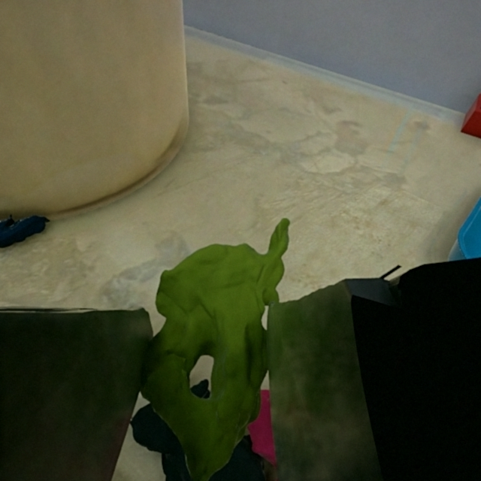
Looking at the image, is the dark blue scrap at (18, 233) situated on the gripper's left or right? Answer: left
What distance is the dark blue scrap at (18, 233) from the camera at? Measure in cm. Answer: 18.5
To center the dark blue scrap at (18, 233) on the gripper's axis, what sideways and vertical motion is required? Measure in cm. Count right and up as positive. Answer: -11.9, -3.6
